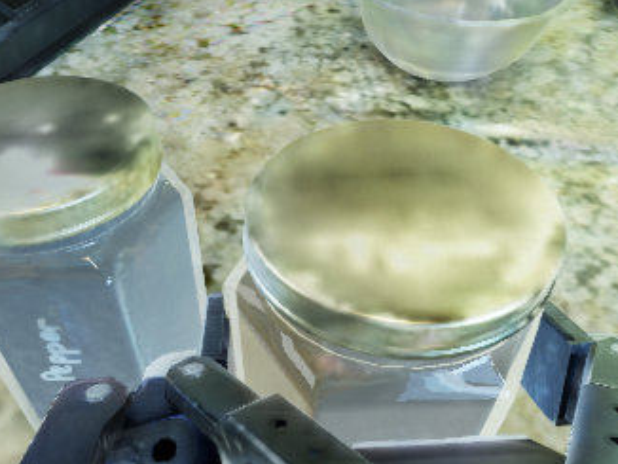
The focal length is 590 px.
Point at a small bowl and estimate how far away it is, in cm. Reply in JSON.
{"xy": [446, 2], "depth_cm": 41.2}
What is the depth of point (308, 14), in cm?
43.6
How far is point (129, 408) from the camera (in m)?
0.12
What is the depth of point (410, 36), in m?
0.33
